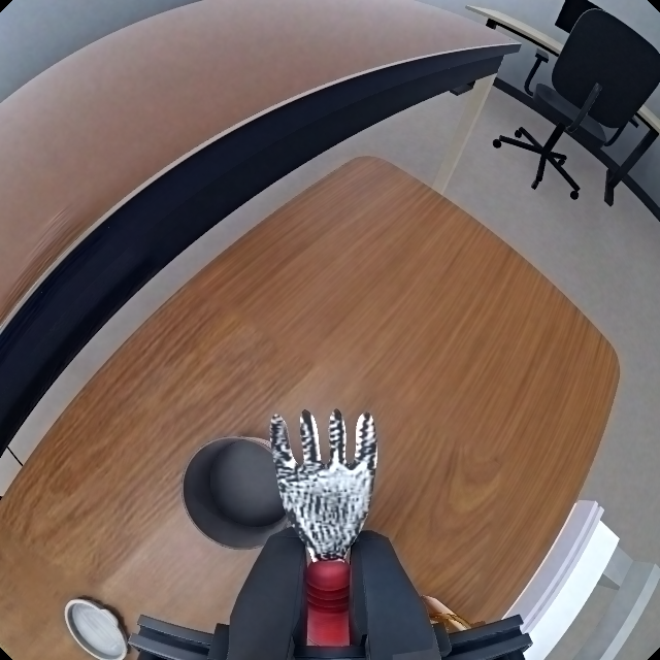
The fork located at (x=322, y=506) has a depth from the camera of 7 cm.
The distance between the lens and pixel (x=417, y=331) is 24 cm.
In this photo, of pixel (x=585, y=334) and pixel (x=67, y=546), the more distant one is pixel (x=585, y=334).
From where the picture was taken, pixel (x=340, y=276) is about 25 cm away.
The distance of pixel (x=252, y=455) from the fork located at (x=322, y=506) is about 14 cm.
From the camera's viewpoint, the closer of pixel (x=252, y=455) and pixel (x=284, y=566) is pixel (x=284, y=566).
